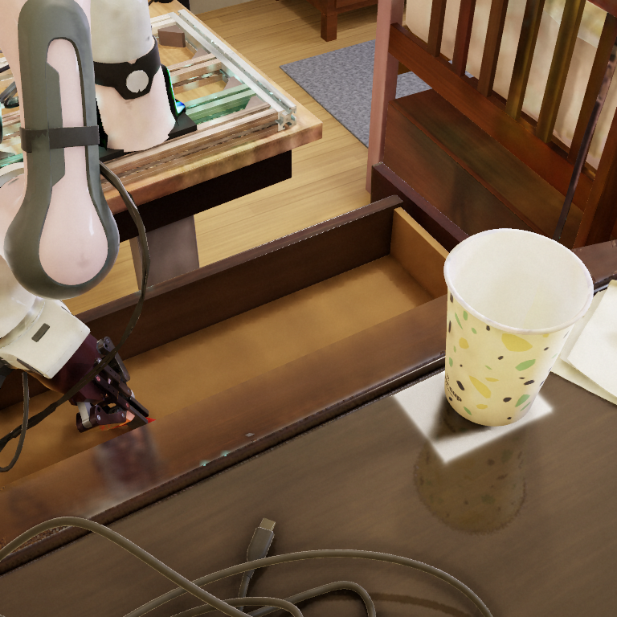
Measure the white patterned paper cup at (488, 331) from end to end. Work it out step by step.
True size ≈ 12.5 cm
Edges: (448, 401), (544, 236)
Size in the image = √((544 − 448)² + (401 − 236)²) = 191 px
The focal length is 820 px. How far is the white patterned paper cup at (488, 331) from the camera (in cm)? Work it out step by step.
Distance = focal length × true size / size in the image = 820 × 12.5 / 191 = 53.7 cm
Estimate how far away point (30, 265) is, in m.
0.714
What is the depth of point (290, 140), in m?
1.382
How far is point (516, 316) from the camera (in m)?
0.558
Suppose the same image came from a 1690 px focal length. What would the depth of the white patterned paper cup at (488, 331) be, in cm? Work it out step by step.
Distance = focal length × true size / size in the image = 1690 × 12.5 / 191 = 110.6 cm
